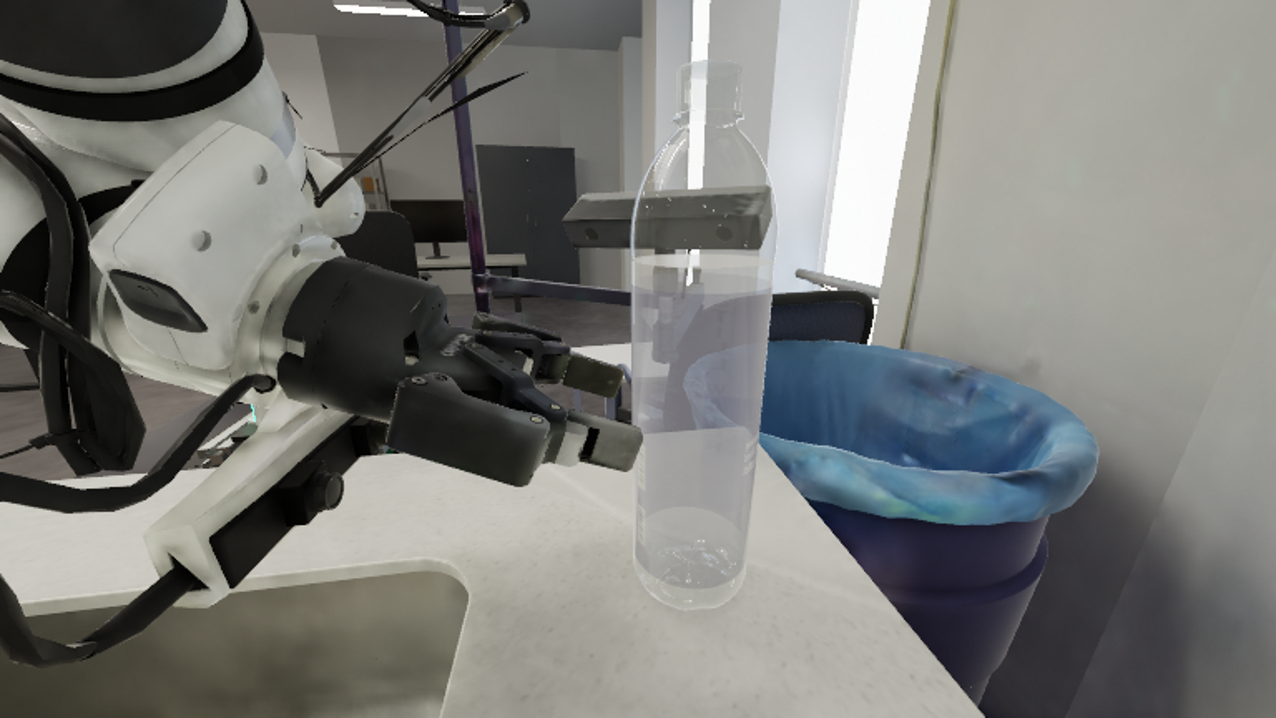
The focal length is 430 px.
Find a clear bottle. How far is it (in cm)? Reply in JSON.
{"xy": [723, 318], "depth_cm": 19.4}
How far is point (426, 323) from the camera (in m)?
0.210
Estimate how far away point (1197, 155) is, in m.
0.545
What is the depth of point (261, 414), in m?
0.649
